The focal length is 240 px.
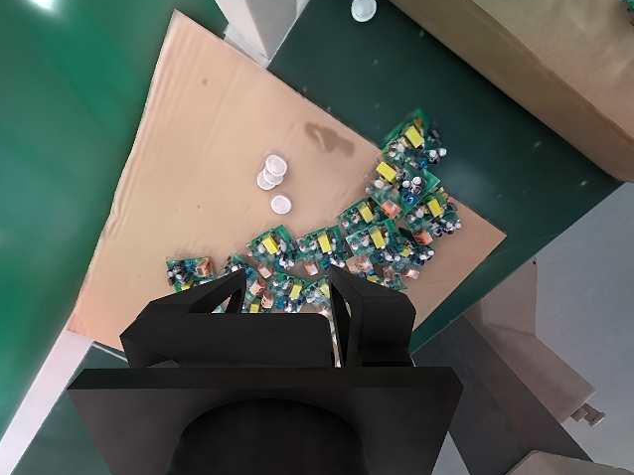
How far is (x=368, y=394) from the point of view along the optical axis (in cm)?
6.7

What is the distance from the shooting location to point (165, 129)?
207 millimetres

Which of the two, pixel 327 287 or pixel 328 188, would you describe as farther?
pixel 327 287

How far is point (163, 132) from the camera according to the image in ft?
0.681

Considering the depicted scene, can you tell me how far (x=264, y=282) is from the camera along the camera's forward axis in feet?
0.875

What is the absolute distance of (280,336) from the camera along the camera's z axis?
81 mm

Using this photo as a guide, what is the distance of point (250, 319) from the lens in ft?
0.283

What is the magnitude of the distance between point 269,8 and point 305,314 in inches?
6.42

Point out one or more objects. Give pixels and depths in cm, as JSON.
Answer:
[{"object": "green circuit board", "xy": [431, 223], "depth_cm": 25.8}, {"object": "brown cardboard sheet", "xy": [201, 212], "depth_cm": 24.1}]

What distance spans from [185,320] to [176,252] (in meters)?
0.205

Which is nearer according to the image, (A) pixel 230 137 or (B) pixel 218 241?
(A) pixel 230 137

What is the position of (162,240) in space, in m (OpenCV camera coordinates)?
(-0.167, 0.003, 0.251)

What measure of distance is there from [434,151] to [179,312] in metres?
0.230

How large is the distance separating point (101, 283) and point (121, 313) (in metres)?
0.045

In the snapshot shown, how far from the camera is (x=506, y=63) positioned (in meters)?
0.171

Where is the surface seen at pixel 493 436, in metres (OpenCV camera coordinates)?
(0.260, 0.294, 0.401)

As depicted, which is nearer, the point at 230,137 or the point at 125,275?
the point at 230,137

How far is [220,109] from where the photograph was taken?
8.03 inches
